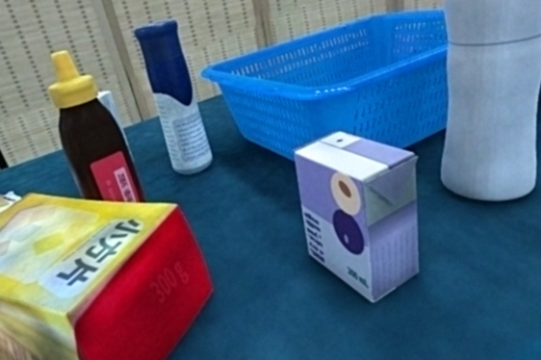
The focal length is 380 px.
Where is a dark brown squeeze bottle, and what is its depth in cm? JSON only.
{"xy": [81, 130], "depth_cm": 33.5}
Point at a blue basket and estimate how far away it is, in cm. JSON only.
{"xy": [413, 86], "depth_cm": 35.7}
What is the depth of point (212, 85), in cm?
128.2
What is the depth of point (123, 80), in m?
1.188
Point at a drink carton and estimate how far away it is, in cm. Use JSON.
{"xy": [353, 189], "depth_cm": 20.9}
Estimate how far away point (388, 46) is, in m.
0.612
